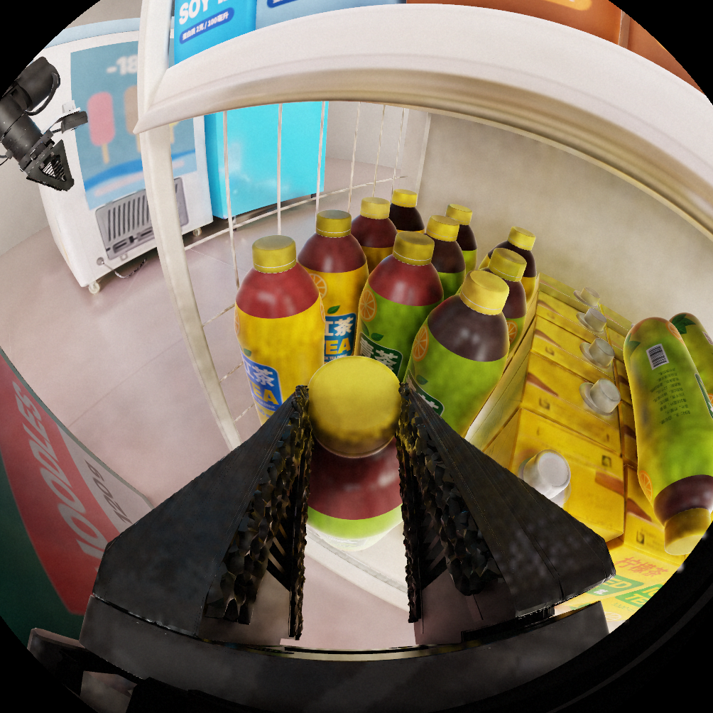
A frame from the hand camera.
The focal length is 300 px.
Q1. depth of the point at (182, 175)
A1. 81.4 cm

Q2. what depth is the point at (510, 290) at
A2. 22.0 cm

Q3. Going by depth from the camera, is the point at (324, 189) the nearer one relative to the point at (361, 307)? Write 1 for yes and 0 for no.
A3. 0

